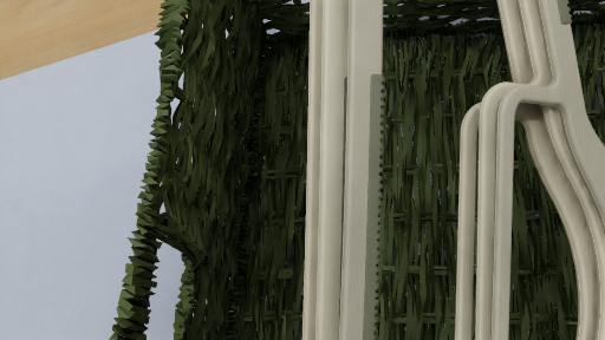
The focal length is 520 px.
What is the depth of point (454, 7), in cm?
28.4
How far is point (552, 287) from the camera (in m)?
0.246
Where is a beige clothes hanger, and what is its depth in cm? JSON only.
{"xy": [365, 74], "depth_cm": 15.7}
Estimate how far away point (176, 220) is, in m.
0.188
